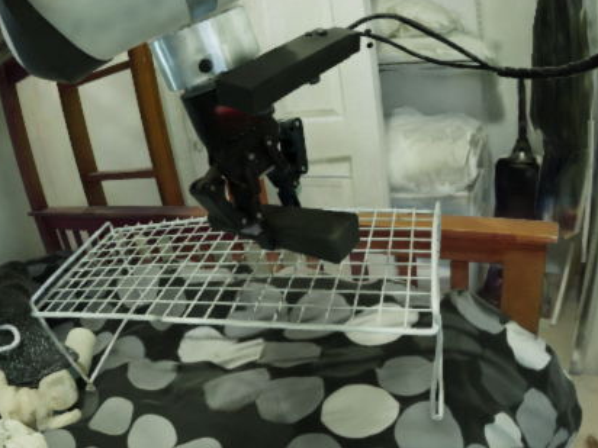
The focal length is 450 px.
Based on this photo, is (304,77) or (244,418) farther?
(244,418)

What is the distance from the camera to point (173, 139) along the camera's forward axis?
2060 mm

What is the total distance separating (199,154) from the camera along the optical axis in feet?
6.688

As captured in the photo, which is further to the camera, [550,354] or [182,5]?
[550,354]

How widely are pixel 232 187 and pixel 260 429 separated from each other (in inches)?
12.78

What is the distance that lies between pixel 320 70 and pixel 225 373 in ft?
1.662

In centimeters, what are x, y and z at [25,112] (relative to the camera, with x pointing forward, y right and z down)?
(146.6, -103.4, -43.9)

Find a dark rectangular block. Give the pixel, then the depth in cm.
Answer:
[340, 226], 40.2 cm

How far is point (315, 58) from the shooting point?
13.00 inches

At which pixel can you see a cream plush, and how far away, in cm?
(23, 403), 56.3 cm

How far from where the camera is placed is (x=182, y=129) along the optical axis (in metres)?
2.009

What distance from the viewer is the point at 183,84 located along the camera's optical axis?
349mm

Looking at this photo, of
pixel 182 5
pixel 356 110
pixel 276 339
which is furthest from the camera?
pixel 356 110

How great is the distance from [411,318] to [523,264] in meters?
0.213

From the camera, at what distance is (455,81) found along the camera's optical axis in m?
2.139

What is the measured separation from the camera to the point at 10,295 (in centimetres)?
81.9

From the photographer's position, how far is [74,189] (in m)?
1.697

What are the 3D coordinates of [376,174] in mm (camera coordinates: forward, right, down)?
(1645, 285, -184)

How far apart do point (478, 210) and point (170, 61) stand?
1.899m
